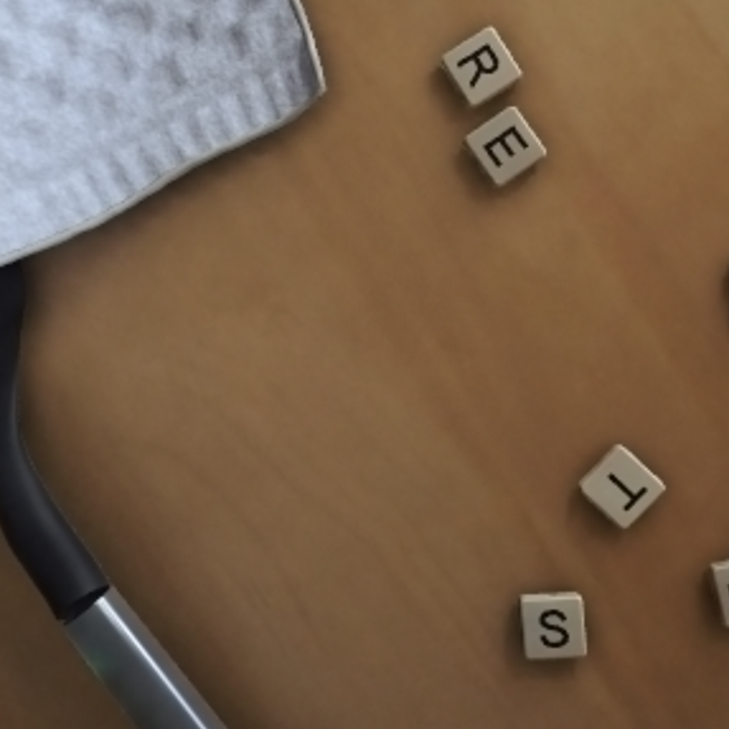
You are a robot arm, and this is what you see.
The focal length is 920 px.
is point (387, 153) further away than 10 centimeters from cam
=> yes
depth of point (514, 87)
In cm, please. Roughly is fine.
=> 28 centimeters
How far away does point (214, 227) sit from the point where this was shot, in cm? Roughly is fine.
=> 29 centimeters
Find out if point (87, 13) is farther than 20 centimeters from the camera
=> yes
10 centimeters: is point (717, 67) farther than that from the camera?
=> yes
